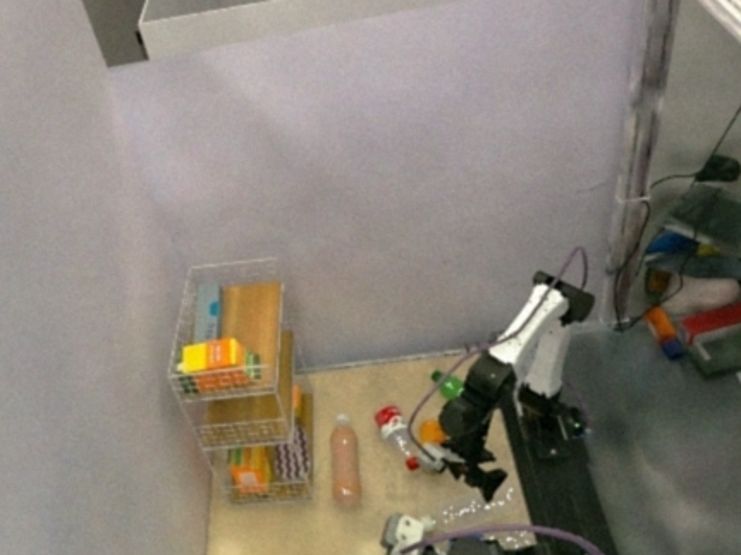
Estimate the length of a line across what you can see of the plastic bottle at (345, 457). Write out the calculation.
True size ≈ 20.7 cm
Opposite edges: (344, 419), (347, 506)
Apparent size = √((347 - 344)² + (506 - 419)²) = 87 px
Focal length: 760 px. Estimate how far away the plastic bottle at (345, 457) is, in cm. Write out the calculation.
Distance = focal length · true size / apparent size = 760 · 20.7 / 87 = 180.8 cm
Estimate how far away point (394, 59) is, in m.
1.464
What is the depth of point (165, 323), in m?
1.617
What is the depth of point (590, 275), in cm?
185.7
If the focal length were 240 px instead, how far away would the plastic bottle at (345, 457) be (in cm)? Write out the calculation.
Distance = focal length · true size / apparent size = 240 · 20.7 / 87 = 57.1 cm
